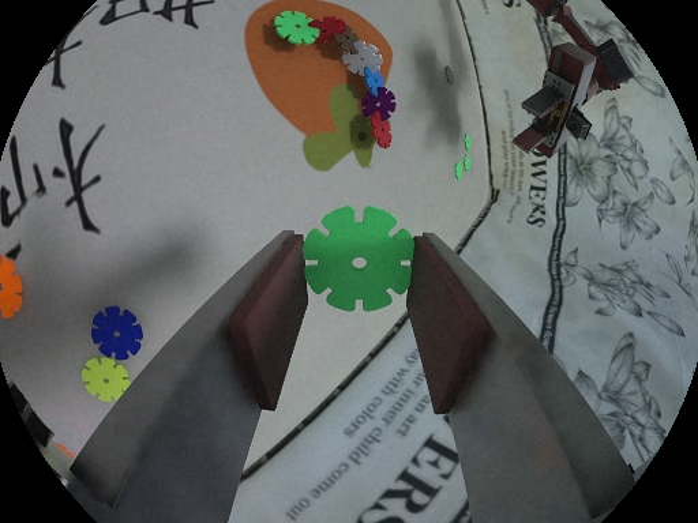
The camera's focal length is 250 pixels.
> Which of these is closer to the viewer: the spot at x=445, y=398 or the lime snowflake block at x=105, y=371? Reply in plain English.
Between the spot at x=445, y=398 and the lime snowflake block at x=105, y=371, the one closer to the camera is the spot at x=445, y=398.
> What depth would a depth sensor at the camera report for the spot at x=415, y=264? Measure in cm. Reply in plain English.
From where the picture was taken, the spot at x=415, y=264 is about 6.6 cm away.
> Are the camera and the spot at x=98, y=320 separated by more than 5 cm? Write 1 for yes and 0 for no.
1
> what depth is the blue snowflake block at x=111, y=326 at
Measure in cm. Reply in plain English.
The z-distance from the camera to the blue snowflake block at x=111, y=326 is 8.8 cm.
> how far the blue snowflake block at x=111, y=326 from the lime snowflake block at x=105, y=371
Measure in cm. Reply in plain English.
The vector from the blue snowflake block at x=111, y=326 to the lime snowflake block at x=105, y=371 has a length of 3.0 cm.
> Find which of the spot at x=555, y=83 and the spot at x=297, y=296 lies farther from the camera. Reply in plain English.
Comparing the spot at x=555, y=83 with the spot at x=297, y=296, the object at greater depth is the spot at x=555, y=83.
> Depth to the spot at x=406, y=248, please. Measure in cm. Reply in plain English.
The spot at x=406, y=248 has a depth from the camera of 6.8 cm.
